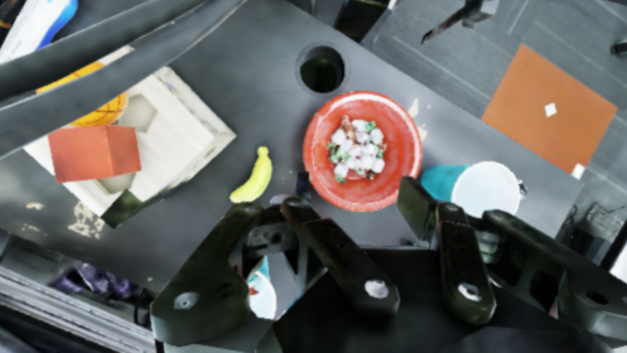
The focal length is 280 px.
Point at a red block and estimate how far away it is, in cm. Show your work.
Location: (87, 163)
Endpoints: (91, 126), (97, 179)
Apparent size = √((97 − 91)² + (179 − 126)²) = 53 px
Real size ≈ 4.6 cm
Distance = focal length × real size ÷ apparent size = 280 × 4.6 ÷ 53 = 24.3 cm
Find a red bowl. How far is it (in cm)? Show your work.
Location: (391, 115)
Endpoints: (319, 193), (404, 108)
Apparent size = √((404 − 319)² + (193 − 108)²) = 120 px
Real size ≈ 17.7 cm
Distance = focal length × real size ÷ apparent size = 280 × 17.7 ÷ 120 = 41.3 cm
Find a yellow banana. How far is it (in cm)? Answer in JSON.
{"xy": [239, 196], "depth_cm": 41.4}
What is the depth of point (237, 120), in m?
0.430
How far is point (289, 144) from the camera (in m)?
0.443
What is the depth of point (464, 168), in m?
0.374
